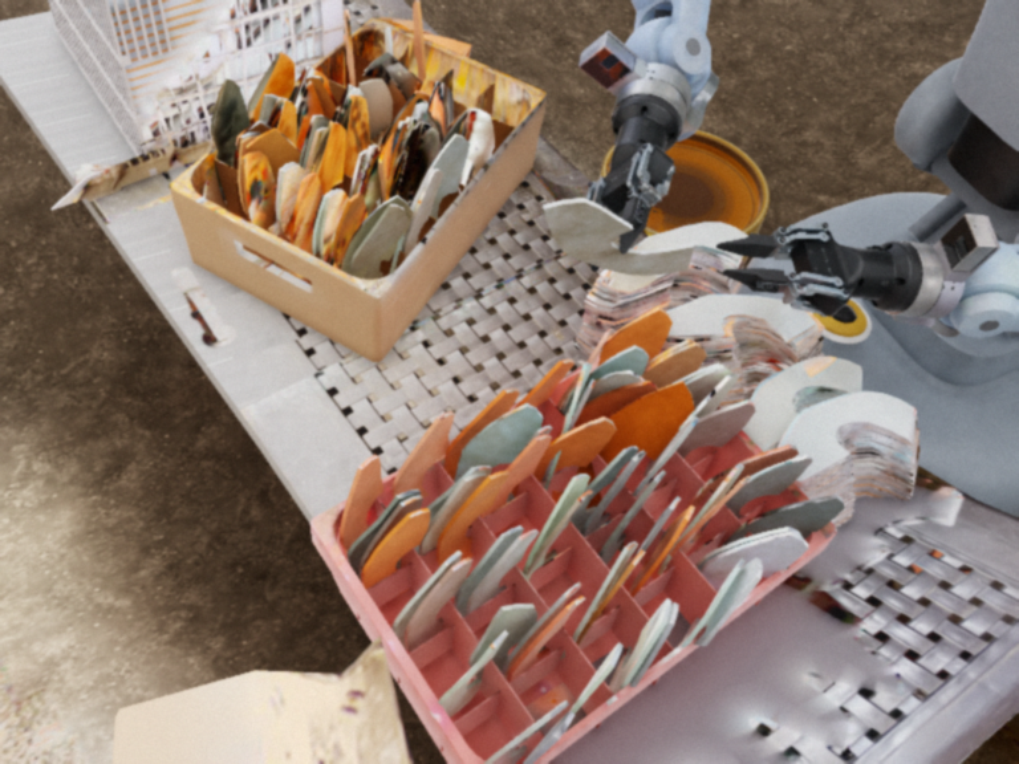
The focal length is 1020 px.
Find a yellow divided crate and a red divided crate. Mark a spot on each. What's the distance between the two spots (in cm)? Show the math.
Yellow divided crate: at (401, 170), depth ~ 122.3 cm
Red divided crate: at (470, 527), depth ~ 101.8 cm
Offset in the image plane ~ 41.0 cm
Depth offset = 122.3 - 101.8 = 20.5 cm
Distance = sqrt(offset in the image plane**2 + depth offset**2) = sqrt(41.0**2 + 20.5**2) = 45.8 cm
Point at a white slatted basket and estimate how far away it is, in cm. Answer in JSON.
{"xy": [84, 25], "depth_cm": 135.1}
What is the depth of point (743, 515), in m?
1.10
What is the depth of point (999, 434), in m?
1.39
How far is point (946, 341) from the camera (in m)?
1.38
